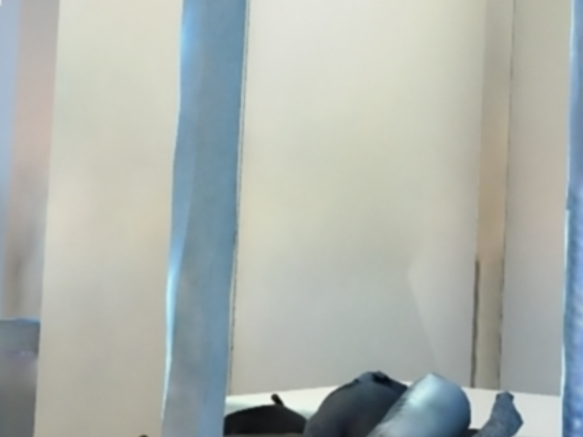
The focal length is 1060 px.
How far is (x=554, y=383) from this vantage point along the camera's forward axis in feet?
4.79

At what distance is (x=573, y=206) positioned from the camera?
83.9 centimetres

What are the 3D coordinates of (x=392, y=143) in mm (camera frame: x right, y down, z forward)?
(156, -116, 1638)

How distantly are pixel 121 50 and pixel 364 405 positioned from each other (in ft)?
4.56

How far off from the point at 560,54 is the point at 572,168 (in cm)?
69.2

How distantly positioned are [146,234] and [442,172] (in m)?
0.60

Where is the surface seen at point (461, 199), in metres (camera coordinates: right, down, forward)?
(0.251, -0.027, 1.562)

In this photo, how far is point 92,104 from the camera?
6.660ft

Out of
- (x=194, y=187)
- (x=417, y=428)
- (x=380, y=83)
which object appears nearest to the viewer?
(x=194, y=187)

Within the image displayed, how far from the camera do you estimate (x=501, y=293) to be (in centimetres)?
151.1

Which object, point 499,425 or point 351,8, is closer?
point 499,425

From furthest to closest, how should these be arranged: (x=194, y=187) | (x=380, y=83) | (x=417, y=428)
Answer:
(x=380, y=83) > (x=417, y=428) > (x=194, y=187)

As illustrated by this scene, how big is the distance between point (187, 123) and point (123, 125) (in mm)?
1589

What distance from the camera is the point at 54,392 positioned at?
6.653ft

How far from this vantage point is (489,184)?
153.4 cm

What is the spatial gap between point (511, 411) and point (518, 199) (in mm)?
841

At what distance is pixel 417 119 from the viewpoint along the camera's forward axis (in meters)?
1.62

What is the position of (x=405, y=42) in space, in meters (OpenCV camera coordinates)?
(0.176, -0.273, 1.640)

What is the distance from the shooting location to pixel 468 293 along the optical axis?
154.4 centimetres

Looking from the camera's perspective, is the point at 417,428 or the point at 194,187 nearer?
the point at 194,187

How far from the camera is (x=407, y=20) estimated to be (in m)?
1.64

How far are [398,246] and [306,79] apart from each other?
1.079 feet
